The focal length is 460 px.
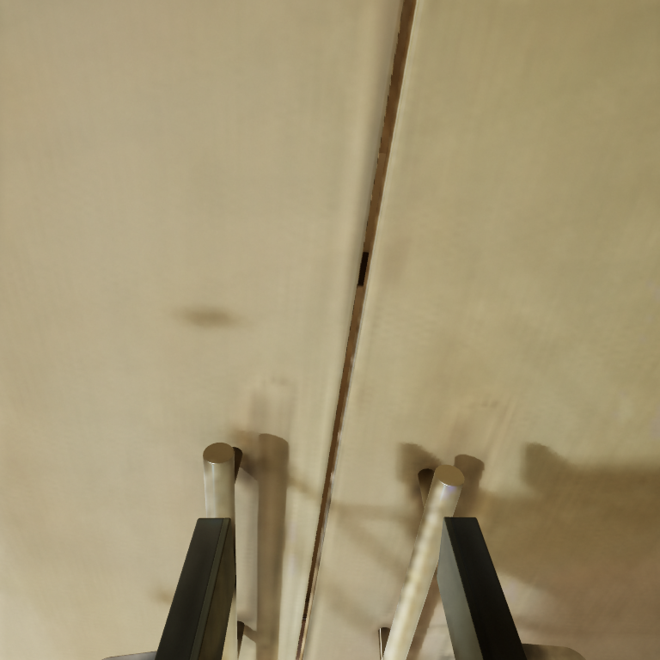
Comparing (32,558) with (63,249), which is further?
(32,558)

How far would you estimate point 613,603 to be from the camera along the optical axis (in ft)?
0.89

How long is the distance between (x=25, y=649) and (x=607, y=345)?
401 mm

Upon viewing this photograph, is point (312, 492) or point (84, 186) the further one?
point (312, 492)

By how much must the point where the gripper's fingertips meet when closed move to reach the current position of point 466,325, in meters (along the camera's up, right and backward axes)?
(0.051, 0.052, -0.072)

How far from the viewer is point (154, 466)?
224mm

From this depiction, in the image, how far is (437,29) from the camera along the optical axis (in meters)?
0.13

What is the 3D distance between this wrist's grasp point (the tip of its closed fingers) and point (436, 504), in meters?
0.09

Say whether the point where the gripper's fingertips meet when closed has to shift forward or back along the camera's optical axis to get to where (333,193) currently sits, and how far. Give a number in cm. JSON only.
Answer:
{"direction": "forward", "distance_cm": 4.8}

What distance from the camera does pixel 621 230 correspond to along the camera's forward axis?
0.16 m

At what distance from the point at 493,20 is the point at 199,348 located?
152mm

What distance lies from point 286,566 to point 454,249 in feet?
0.66

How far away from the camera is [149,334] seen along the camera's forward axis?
0.19m

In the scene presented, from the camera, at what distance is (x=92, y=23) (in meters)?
0.14

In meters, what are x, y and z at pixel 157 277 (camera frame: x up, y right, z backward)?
(0.020, -0.066, -0.175)

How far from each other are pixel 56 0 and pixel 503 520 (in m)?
0.28

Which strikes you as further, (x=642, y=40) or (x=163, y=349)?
(x=163, y=349)

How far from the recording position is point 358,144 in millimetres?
150

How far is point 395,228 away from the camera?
164 mm

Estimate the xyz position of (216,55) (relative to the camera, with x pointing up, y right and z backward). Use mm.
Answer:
(83, -34, -139)

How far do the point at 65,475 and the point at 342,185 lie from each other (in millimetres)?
196

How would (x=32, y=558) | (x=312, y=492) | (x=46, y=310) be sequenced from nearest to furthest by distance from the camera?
(x=46, y=310) < (x=312, y=492) < (x=32, y=558)

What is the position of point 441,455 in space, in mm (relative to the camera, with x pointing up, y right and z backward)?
(-59, 52, -216)

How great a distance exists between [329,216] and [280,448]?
0.369ft

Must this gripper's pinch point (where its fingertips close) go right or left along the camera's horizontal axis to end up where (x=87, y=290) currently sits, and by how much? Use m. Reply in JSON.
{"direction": "left", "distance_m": 0.096}

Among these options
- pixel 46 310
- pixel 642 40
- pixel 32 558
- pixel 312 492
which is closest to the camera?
pixel 642 40

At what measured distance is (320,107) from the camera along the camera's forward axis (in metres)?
0.14
